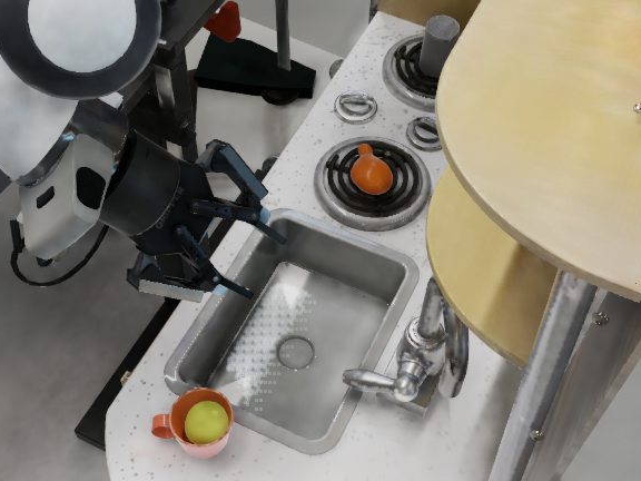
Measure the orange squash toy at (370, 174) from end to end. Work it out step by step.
Real size ≈ 5.0 cm
Opposite edges: (357, 159), (386, 191)
Size in the image = √((386 − 357)² + (191 − 159)²) = 43 px
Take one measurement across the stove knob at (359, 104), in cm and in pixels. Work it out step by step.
Real size ≈ 4.2 cm
Opposite edges: (339, 104), (373, 104)
Size in the image = 373 − 339 = 34 px
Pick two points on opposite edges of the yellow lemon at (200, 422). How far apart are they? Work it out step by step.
Real size ≈ 3.8 cm
Opposite edges: (185, 422), (227, 422)
Size in the image = 227 − 185 = 42 px
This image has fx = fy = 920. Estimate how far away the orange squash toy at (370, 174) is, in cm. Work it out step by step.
Distance from the camera = focal length × real size ÷ size in the image = 920 × 5.0 ÷ 43 = 107.0 cm
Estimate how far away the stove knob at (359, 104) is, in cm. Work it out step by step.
Distance from the camera = focal length × real size ÷ size in the image = 920 × 4.2 ÷ 34 = 113.6 cm
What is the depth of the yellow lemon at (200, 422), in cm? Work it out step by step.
Distance from the camera = focal length × real size ÷ size in the image = 920 × 3.8 ÷ 42 = 83.2 cm
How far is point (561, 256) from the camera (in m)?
0.475
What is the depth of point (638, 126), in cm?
53.4
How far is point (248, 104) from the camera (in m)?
1.889
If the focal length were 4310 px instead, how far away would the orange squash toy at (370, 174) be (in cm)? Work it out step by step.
Distance from the camera = focal length × real size ÷ size in the image = 4310 × 5.0 ÷ 43 = 501.2 cm
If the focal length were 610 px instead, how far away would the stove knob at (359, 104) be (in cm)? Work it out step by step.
Distance from the camera = focal length × real size ÷ size in the image = 610 × 4.2 ÷ 34 = 75.4 cm
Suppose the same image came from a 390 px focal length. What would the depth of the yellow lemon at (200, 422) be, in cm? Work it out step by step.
Distance from the camera = focal length × real size ÷ size in the image = 390 × 3.8 ÷ 42 = 35.3 cm
